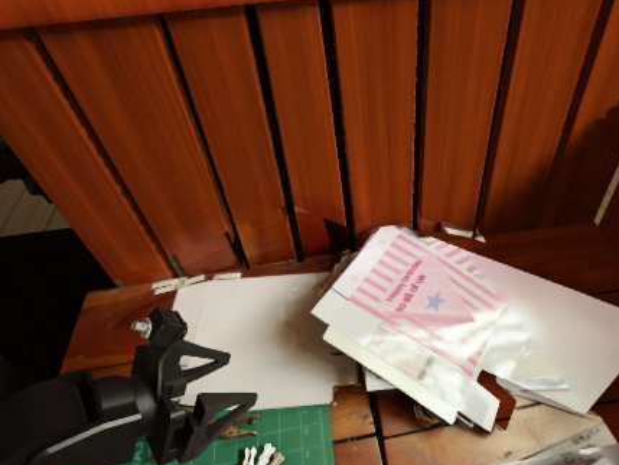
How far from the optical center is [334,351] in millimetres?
619

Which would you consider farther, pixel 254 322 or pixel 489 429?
pixel 254 322

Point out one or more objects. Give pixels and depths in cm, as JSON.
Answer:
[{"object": "pink striped packaging", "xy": [409, 299], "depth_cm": 60.9}]

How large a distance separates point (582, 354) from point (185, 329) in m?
0.47

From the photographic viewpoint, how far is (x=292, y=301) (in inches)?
27.03

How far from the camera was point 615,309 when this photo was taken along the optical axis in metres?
0.57

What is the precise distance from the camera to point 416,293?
61.3 centimetres

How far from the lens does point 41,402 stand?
0.42m

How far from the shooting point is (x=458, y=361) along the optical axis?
55.6 cm

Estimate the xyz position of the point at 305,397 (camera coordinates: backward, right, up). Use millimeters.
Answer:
(-583, -3, -204)

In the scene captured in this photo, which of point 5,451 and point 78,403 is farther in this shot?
point 78,403

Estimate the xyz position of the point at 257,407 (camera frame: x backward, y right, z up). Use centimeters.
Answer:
(-58.5, -6.1, -21.4)

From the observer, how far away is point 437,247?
653mm

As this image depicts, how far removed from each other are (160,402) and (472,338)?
1.191ft

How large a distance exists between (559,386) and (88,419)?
1.641 ft

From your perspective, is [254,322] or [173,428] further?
[254,322]

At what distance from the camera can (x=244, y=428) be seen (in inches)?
22.73

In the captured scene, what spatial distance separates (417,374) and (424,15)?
0.41m
